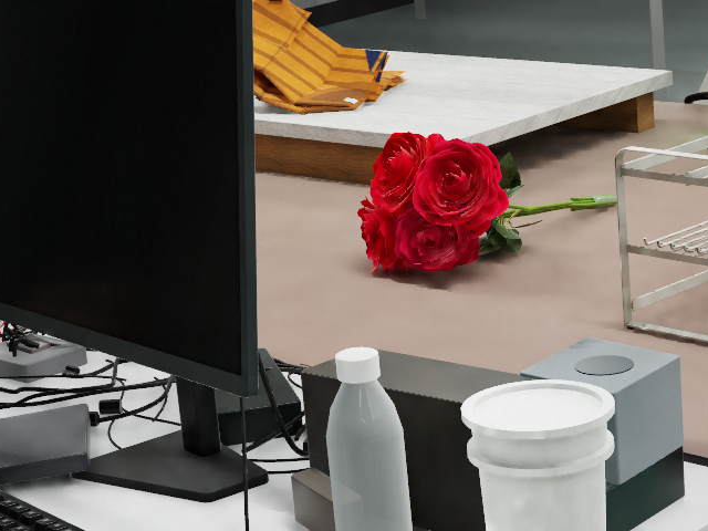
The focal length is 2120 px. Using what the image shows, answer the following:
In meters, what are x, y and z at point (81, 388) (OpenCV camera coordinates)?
(-0.263, 0.119, 2.041)

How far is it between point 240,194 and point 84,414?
48.2cm

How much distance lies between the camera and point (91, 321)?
169.1cm

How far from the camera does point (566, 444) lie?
1.48 m

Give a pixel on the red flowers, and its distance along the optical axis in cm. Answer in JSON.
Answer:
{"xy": [412, 180], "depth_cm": 233.1}

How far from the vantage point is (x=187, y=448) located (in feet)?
6.07

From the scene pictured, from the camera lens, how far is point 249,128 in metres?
1.51

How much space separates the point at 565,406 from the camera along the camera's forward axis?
1523 millimetres

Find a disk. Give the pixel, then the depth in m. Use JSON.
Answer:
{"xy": [40, 431], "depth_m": 1.897}

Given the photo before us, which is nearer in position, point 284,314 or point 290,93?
point 284,314

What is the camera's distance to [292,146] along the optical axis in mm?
2892

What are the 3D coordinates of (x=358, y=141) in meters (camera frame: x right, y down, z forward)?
(0.007, -0.163, 2.773)

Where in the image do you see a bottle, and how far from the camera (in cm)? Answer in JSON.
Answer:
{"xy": [382, 475], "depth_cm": 154.5}

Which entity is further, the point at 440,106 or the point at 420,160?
the point at 440,106

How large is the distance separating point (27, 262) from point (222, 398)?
0.24 meters

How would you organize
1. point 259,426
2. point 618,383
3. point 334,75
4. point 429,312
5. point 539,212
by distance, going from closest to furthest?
point 618,383
point 259,426
point 429,312
point 539,212
point 334,75

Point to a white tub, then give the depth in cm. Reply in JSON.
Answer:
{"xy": [516, 430], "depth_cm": 147.2}

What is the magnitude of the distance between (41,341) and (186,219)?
0.62 metres

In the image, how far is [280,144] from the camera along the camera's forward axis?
114.45 inches

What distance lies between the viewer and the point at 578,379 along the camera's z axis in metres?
1.61

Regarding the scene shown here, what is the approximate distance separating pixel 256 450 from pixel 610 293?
1.732 feet
